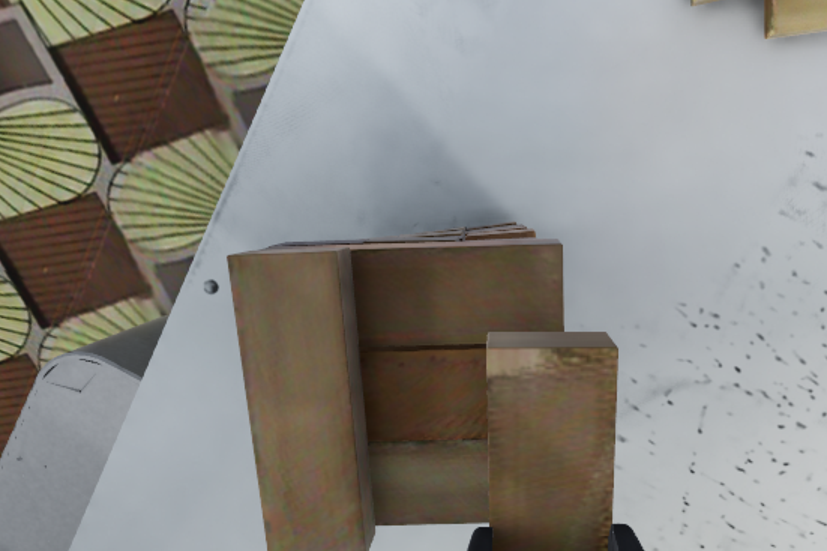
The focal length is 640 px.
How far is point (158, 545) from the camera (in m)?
0.332
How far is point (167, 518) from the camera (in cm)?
32.9
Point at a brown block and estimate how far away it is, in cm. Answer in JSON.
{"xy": [553, 457], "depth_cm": 11.4}
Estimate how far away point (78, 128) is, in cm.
77.7
